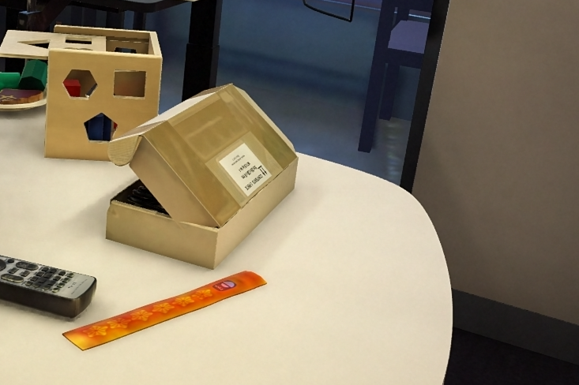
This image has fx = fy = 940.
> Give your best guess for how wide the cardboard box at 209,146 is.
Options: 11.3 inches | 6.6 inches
6.6 inches
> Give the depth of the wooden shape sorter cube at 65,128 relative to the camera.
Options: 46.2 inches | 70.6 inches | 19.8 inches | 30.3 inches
46.2 inches
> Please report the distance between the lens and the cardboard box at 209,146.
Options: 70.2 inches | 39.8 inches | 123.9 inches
39.8 inches
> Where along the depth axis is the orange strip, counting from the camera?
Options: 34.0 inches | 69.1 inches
34.0 inches
